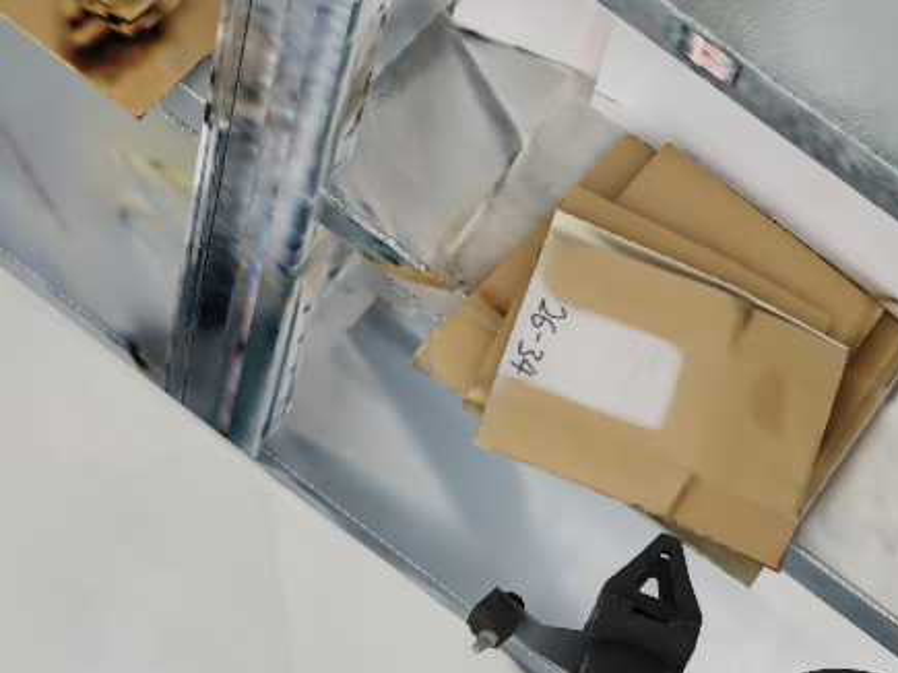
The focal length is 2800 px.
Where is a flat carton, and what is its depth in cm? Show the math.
Location: (680, 403)
Endpoints: (514, 326), (817, 455)
Size in the image = √((817 - 514)² + (455 - 326)²) = 329 px
True size ≈ 22.4 cm
Depth = focal length × true size / size in the image = 2800 × 22.4 / 329 = 190.6 cm
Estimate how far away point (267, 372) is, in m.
2.192
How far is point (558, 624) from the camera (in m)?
2.306
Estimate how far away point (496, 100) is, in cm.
203.0
